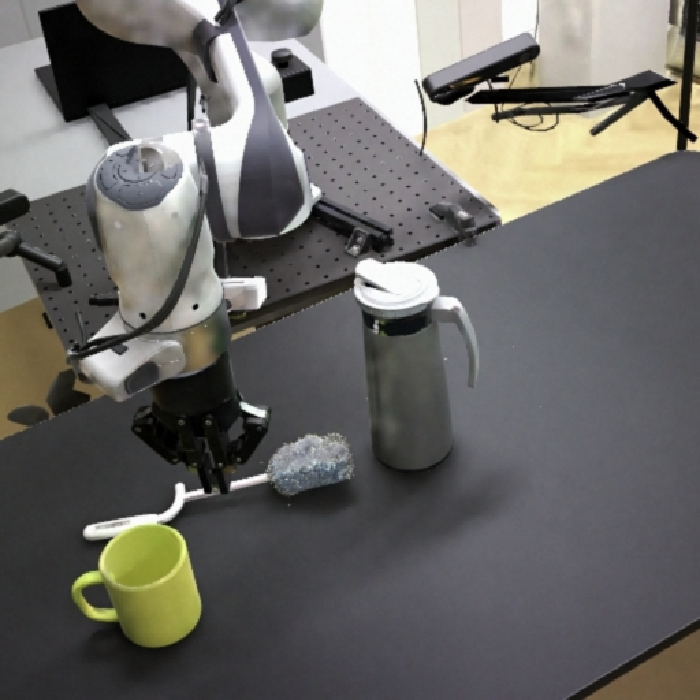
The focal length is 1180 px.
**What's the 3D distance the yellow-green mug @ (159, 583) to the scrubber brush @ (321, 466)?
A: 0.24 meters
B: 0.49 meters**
A

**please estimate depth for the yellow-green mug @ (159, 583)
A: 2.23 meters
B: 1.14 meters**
B

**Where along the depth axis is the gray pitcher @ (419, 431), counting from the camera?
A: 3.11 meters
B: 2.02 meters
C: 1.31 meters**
C

